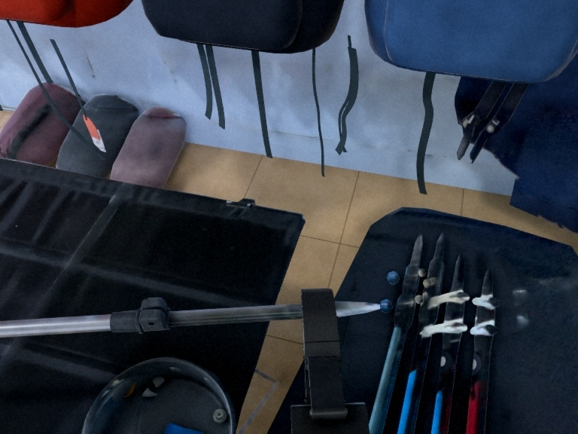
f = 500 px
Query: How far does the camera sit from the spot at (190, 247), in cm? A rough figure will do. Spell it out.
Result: seventy centimetres
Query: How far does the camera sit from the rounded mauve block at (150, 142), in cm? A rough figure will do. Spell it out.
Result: one hundred forty-one centimetres
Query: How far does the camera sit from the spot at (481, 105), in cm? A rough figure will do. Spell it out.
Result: eighty centimetres
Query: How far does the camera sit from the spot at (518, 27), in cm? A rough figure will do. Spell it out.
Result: fifty-five centimetres
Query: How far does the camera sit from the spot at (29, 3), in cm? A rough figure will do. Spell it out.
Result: seventy centimetres
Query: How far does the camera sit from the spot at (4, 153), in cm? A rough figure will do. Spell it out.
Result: one hundred forty-four centimetres
